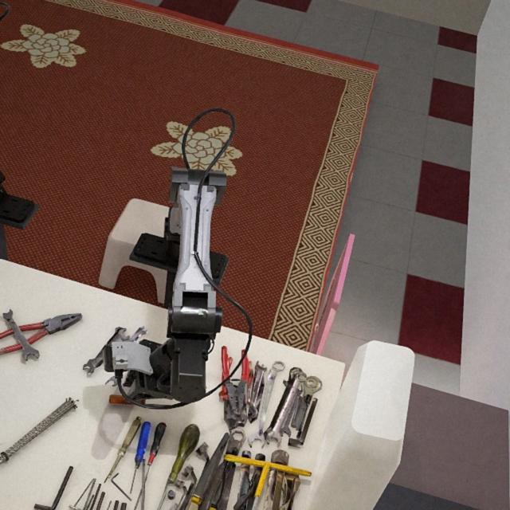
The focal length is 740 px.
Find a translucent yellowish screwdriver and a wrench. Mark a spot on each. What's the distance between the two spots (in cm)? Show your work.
Translucent yellowish screwdriver: at (130, 435), depth ≈ 132.7 cm
Wrench: at (256, 435), depth ≈ 137.4 cm
Gap across the image ≈ 22.7 cm
Depth gap = 137.4 - 132.7 = 4.7 cm
Straight-line distance = sqrt(gap across the image^2 + depth gap^2) = sqrt(22.7^2 + 4.7^2) = 23.2 cm
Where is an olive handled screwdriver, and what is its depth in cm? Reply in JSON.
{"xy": [186, 445], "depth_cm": 131.4}
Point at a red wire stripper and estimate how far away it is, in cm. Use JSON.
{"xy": [239, 391], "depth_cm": 141.6}
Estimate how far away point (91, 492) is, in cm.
125.1
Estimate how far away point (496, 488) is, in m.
1.380
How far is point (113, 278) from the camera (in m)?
1.955
